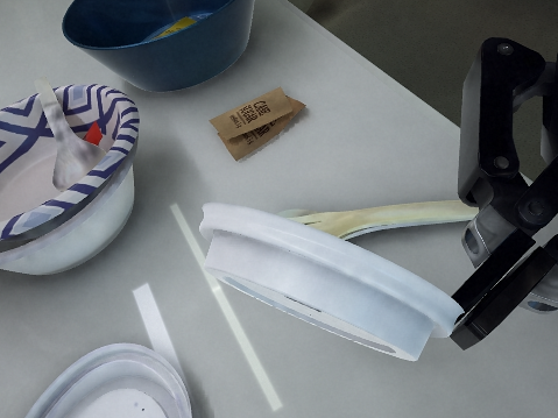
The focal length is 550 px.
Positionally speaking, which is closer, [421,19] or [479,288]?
[479,288]

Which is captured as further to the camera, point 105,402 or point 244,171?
point 244,171

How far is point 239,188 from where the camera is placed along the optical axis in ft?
1.221

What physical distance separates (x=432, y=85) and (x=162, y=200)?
4.889 feet

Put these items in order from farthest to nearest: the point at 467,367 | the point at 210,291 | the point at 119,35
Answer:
1. the point at 119,35
2. the point at 210,291
3. the point at 467,367

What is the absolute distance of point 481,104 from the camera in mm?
193

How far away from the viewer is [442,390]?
0.826ft

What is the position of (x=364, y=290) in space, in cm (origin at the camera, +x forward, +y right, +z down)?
(14.9, 2.3, 2.2)

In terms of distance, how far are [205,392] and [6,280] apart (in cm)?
17.9

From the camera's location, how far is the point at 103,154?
1.115 feet

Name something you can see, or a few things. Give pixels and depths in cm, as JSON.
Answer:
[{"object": "dark blue bowl", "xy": [225, 11], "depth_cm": 40.7}, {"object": "sugar packet", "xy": [262, 110], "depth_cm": 40.5}, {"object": "white cup lid", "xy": [313, 263], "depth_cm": 14.9}]

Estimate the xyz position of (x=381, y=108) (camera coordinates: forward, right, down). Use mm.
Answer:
(387, 72, -71)

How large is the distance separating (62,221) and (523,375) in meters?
0.263

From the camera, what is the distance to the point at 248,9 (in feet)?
1.448

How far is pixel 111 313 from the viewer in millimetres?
330

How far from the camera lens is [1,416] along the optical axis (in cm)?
30.3

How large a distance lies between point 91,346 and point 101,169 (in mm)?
102

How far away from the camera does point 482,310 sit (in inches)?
6.57
